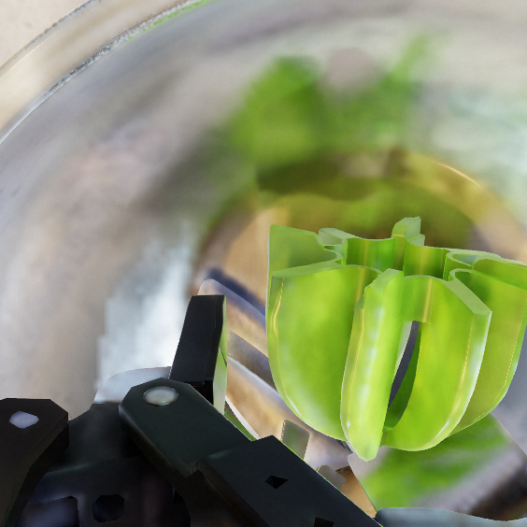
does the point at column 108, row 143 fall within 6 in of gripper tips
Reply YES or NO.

YES

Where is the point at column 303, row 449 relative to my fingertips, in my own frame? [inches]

0.7 in to the left, 2.1 in down and 1.1 in forward

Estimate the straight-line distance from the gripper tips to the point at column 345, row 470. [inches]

About 3.0 in

